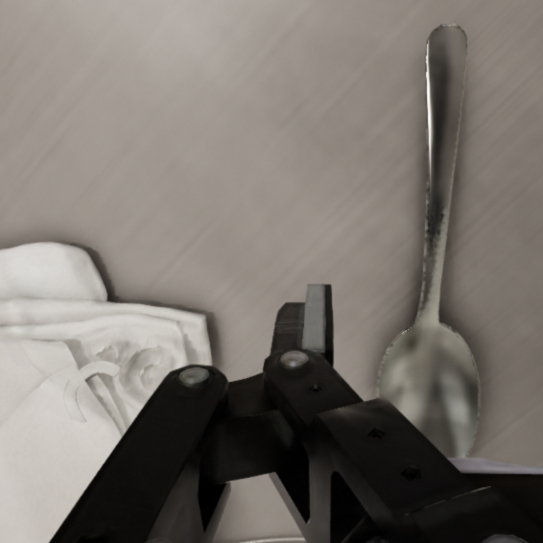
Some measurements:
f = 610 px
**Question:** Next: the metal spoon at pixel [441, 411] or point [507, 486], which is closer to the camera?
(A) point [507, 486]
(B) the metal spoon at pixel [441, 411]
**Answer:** A

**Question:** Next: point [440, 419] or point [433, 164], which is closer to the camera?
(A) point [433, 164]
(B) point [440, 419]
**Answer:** A

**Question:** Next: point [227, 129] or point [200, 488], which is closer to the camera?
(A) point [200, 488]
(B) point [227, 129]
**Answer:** A

